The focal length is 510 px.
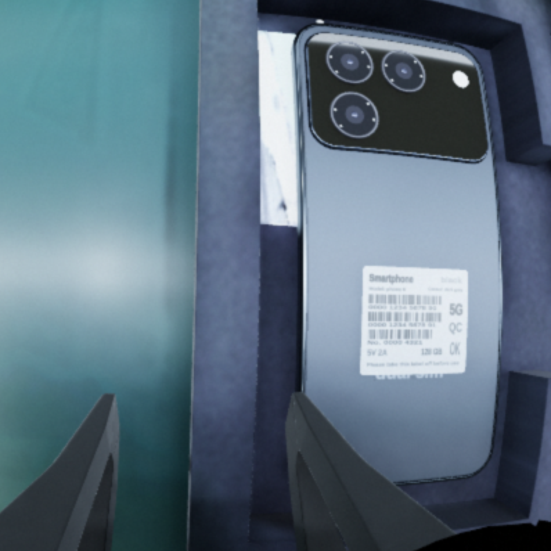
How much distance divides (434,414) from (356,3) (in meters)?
0.145

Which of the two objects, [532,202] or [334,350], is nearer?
[334,350]

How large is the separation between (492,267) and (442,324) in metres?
0.029

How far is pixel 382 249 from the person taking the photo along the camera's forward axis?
0.165m

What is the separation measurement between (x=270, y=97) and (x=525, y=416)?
0.144m

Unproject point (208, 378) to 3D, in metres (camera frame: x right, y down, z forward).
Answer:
(-0.018, 0.028, 0.137)

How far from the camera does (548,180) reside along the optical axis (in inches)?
7.42

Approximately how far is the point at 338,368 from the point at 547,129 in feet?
0.374

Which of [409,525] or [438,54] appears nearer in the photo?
[409,525]

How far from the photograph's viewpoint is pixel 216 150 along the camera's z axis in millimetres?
141

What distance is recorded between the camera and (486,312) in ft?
0.559

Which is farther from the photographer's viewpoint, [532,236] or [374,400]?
[532,236]

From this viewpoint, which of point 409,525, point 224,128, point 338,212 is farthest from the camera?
point 338,212

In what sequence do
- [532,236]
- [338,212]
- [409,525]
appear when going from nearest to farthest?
[409,525] → [338,212] → [532,236]

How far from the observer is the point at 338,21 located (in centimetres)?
17.7

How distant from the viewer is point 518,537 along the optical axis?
0.047ft

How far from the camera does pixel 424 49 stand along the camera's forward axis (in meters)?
0.172

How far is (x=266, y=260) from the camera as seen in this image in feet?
0.544

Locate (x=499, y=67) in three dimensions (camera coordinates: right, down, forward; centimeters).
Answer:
(9.4, -8.4, 18.3)

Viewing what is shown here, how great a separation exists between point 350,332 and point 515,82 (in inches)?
4.59

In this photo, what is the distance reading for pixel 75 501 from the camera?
7.5 cm

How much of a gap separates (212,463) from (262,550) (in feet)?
0.107

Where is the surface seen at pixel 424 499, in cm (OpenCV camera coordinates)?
(5.8, 8.1, 17.1)
